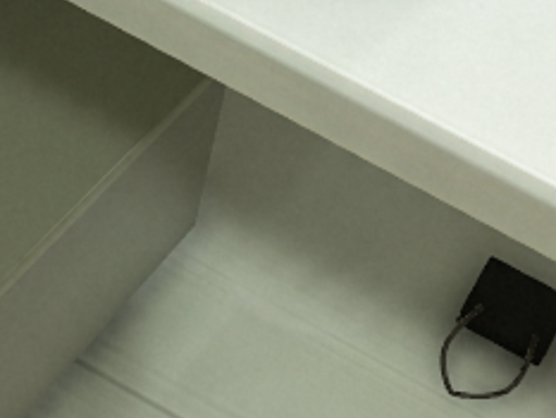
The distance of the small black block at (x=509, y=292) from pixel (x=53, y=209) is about 0.212m.
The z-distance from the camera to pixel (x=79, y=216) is 0.499m.
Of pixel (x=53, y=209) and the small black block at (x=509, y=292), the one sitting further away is the small black block at (x=509, y=292).
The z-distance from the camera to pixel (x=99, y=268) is 0.545m.
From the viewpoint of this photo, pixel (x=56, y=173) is 0.496m away.
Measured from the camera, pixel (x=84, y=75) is 0.525m away.
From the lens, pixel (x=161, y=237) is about 0.592m away.
